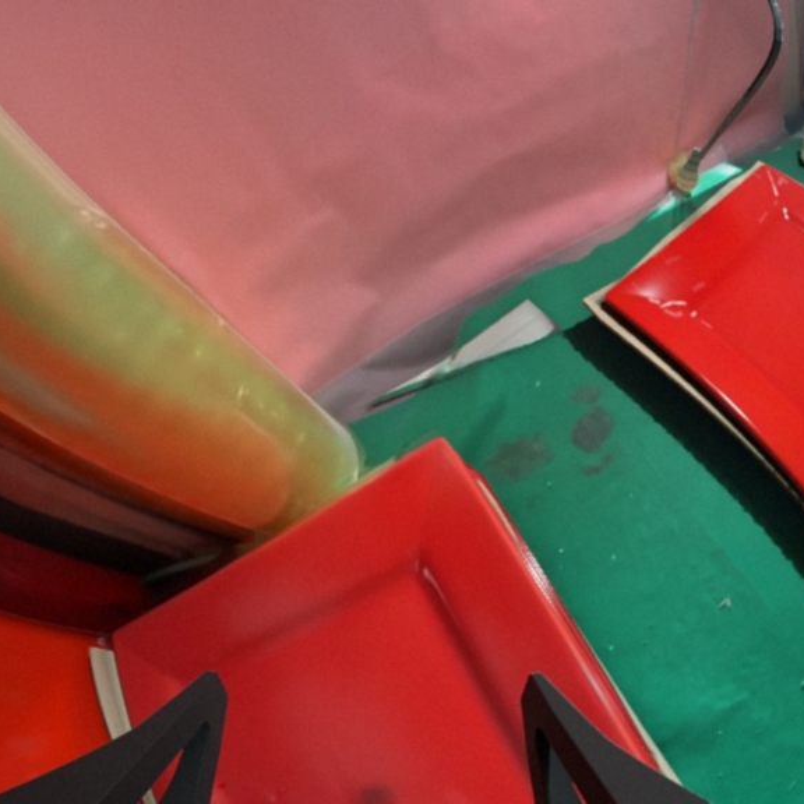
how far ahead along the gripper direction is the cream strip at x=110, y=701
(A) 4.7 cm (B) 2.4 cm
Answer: A
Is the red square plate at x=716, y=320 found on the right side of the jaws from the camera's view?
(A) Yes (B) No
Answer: A
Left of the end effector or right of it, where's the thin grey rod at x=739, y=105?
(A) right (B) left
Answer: A
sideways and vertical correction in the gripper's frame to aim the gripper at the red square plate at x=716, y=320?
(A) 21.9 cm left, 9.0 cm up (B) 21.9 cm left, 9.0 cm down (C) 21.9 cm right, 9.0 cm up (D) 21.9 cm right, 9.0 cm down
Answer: C
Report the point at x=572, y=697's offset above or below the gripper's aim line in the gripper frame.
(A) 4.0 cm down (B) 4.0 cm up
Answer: A
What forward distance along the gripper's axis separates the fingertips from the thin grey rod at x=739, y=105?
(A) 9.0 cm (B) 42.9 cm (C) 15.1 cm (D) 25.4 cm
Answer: C
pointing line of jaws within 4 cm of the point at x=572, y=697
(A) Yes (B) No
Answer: B
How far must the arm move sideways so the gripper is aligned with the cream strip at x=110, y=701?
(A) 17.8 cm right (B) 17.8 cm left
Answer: B
